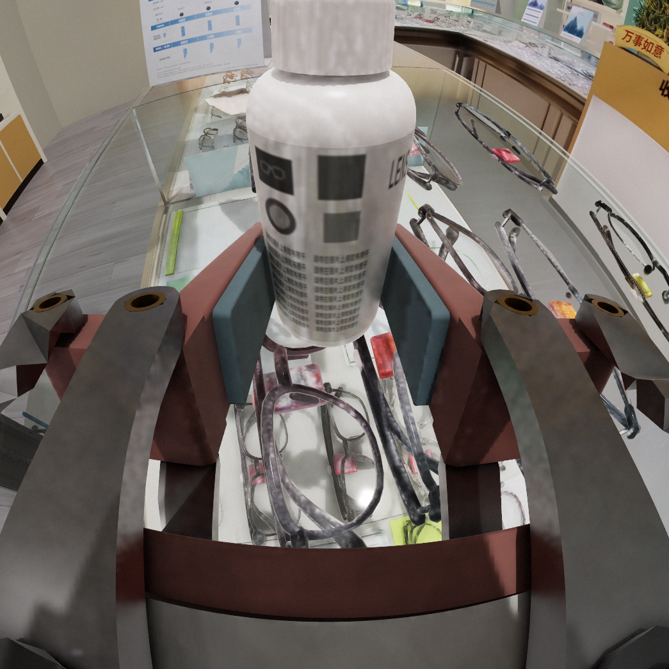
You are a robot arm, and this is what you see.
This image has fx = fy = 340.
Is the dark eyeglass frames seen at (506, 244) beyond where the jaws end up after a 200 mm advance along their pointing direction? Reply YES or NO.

NO

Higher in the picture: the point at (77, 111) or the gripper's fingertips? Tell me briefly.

The point at (77, 111) is higher in the picture.

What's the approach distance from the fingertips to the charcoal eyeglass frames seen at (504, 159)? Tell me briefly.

Still 186 mm.

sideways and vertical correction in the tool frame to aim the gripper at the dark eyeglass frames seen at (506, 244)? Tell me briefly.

You'd move 106 mm right and 14 mm down.

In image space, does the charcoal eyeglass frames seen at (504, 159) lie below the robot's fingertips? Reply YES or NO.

NO.

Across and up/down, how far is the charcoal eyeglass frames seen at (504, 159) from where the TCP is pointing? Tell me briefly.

Shift it 158 mm right and 37 mm up.

